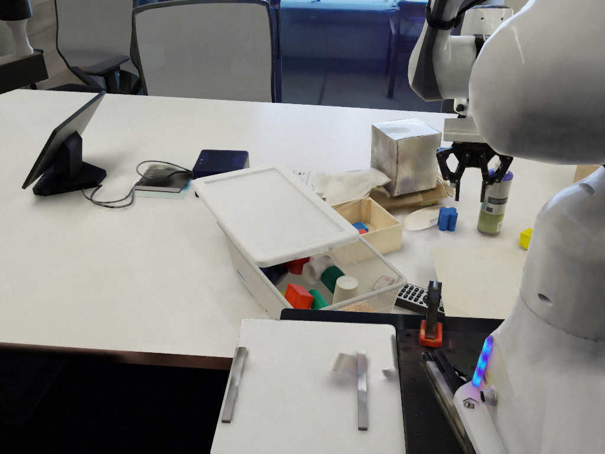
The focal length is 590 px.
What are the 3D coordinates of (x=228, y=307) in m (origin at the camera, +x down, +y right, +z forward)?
(0.142, -0.130, 1.037)

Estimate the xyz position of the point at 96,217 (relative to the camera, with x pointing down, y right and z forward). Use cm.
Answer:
(-2.2, -45.9, 130.1)

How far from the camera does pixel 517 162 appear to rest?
154.3 centimetres

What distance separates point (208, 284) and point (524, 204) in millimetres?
753

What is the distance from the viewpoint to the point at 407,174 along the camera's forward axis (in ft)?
4.129

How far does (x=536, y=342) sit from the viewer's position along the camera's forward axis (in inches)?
19.72

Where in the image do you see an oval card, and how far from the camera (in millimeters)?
(418, 221), 1279 millimeters

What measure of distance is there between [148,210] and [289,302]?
1.628 feet

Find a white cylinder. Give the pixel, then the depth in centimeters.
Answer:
(323,263), 107.9 centimeters

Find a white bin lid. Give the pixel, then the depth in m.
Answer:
(263, 197), 1.139 m

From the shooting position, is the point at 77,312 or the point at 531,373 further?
the point at 77,312

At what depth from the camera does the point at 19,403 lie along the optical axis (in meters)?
1.794

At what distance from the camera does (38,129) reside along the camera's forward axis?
173.4cm

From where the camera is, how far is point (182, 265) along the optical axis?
1144mm

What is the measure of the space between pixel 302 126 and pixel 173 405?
0.941 metres

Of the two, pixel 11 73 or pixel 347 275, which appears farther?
pixel 347 275

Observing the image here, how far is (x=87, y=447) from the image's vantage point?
1674mm

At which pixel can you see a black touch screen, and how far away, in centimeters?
(55, 158), 138.5 centimeters

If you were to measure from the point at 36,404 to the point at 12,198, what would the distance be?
755mm

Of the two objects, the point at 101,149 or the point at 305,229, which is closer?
the point at 305,229

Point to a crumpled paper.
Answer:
[351,188]

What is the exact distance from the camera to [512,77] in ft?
1.238
